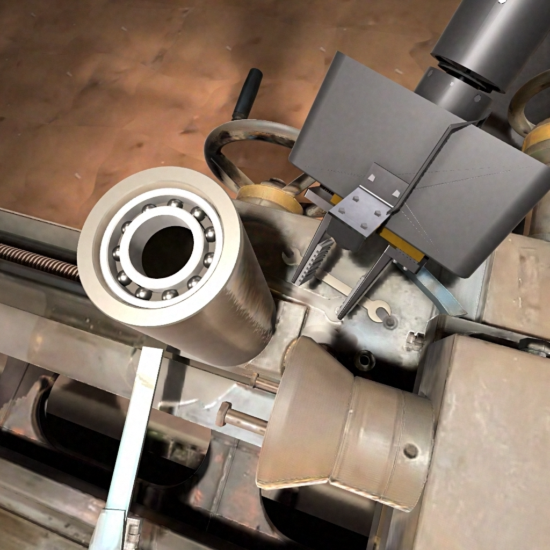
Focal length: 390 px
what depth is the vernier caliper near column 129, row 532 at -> 0.301 metres
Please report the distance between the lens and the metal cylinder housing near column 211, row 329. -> 0.228 metres
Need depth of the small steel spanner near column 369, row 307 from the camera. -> 0.368 metres
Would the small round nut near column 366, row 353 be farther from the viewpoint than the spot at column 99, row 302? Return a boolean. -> True
